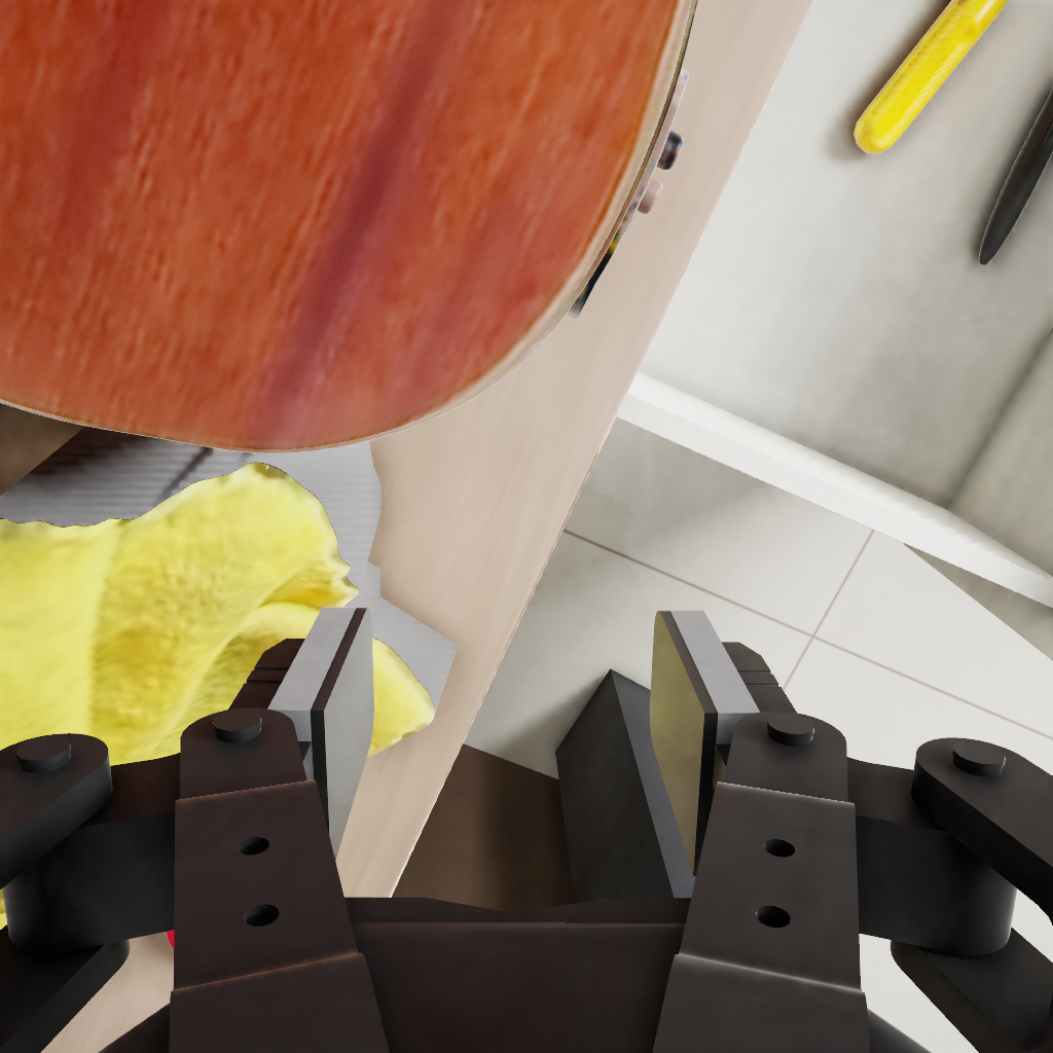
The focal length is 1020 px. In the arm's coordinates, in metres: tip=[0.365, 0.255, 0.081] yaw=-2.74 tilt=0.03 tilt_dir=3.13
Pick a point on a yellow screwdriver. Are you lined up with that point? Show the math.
Yellow screwdriver: at (956, 33)
Going straight down, the gripper lands at: (498, 439)
Offset right in the image ≈ 0.196 m
Offset up in the image ≈ 0.145 m
Image right, in the arm's axes = (cos(yaw), sin(yaw)) = (cos(-2.74), sin(-2.74)) = (-0.920, -0.391)
Image up, in the arm's axes = (-sin(yaw), cos(yaw)) = (0.391, -0.920)
Move = offset right * image right + offset up * image up = 0.196 * (-0.920, -0.391) + 0.145 * (0.391, -0.920) = (-0.124, -0.210) m
Goal = tip + move = (0.365, 0.255) + (-0.124, -0.210) = (0.241, 0.045) m
Length of the move = sqrt((-0.124)^2 + (-0.210)^2) = 0.244 m
Lined up (within 0.02 m)? 0.244 >= 0.02, so no
